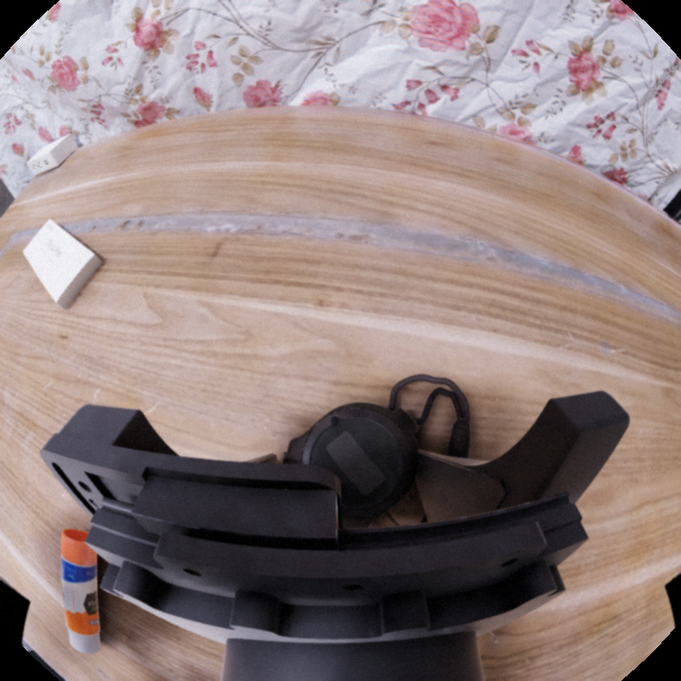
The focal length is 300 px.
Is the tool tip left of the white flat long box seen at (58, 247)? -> No
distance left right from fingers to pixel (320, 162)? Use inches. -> left: 0.8
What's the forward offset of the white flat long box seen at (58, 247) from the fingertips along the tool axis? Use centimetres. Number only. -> 14.4
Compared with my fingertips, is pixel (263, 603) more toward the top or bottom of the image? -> Bottom
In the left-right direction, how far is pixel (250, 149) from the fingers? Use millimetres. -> left: 105
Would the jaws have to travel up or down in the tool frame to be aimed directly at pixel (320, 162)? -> up
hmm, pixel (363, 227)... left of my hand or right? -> right
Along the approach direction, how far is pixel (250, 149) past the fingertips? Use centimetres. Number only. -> 25.8
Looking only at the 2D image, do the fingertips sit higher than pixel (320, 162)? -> No
